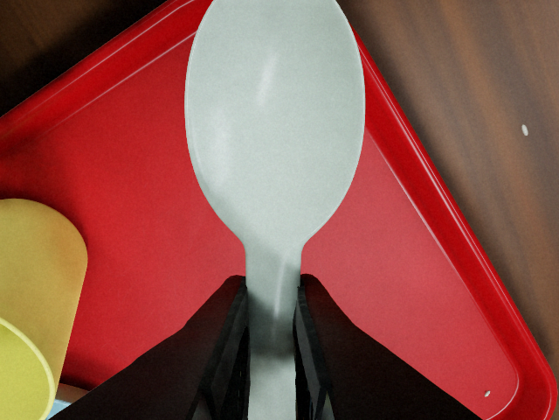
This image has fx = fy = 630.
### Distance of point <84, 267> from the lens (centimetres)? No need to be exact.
29 centimeters

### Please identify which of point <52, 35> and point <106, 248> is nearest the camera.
point <52, 35>

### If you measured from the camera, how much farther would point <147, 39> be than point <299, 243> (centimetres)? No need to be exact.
11 centimeters

